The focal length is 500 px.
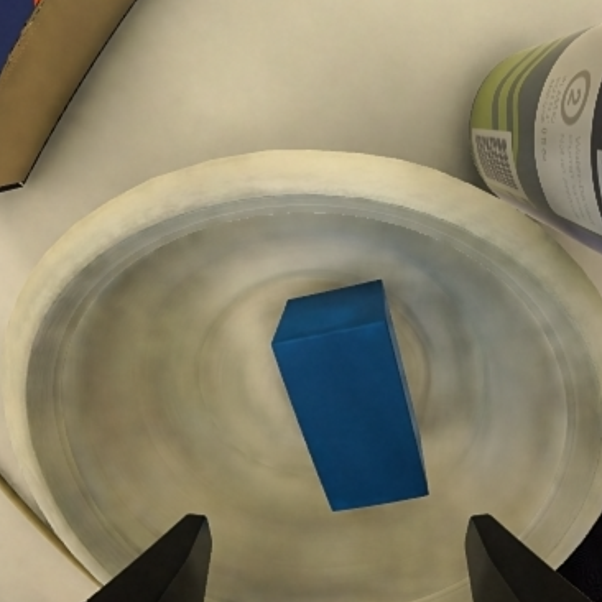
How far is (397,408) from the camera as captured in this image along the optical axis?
128 mm

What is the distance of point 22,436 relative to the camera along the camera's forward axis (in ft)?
0.375

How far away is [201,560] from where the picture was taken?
94 millimetres

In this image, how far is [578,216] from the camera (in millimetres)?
76

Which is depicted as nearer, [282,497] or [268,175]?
[268,175]

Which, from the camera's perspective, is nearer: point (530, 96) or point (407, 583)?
point (530, 96)

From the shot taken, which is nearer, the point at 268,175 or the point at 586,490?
the point at 268,175

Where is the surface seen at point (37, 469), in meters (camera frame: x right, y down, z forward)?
(-0.069, 0.048, 0.118)

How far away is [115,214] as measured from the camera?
89mm

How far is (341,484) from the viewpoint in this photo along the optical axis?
0.458ft

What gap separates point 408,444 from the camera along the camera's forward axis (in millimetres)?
132

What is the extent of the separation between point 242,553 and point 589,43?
6.96 inches

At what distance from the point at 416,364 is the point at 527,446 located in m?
0.044

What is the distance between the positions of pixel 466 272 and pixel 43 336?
0.338ft

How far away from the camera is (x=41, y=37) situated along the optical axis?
10.3cm

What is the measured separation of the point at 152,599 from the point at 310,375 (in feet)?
0.224

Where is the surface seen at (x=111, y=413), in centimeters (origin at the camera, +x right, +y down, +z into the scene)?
(-5.8, 3.7, 14.7)
